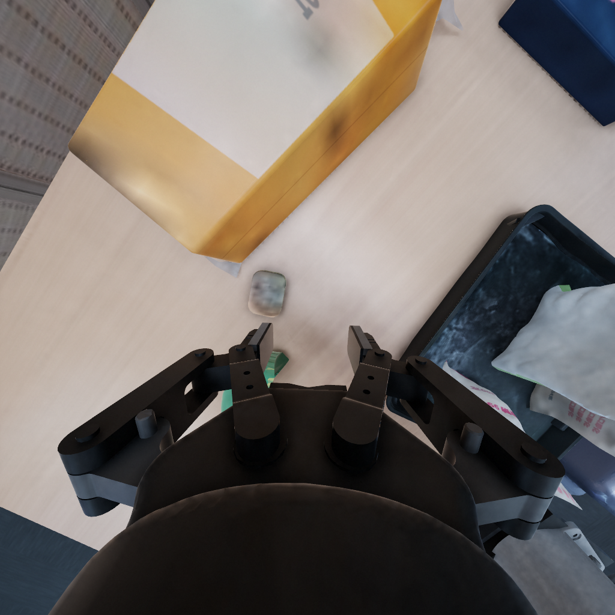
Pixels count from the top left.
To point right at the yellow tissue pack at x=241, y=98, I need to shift 52 millimeters to the left and 164 millimeters up.
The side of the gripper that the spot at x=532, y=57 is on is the right.
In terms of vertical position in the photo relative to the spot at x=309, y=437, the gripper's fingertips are further up.
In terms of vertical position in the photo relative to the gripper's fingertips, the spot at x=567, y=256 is further up.
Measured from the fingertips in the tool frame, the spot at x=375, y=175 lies 68 millimeters to the right, 134 millimeters up and 127 millimeters forward.
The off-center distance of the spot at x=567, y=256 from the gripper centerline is 303 millimeters to the right.
